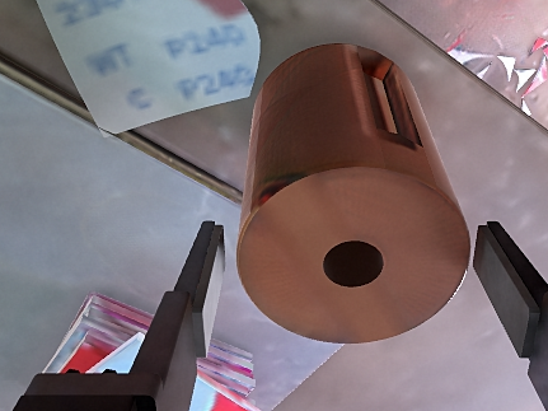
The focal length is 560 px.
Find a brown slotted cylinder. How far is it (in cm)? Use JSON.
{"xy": [374, 177], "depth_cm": 17.2}
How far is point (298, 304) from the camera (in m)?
0.200
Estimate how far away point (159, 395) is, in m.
0.119
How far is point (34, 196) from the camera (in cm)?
27.5
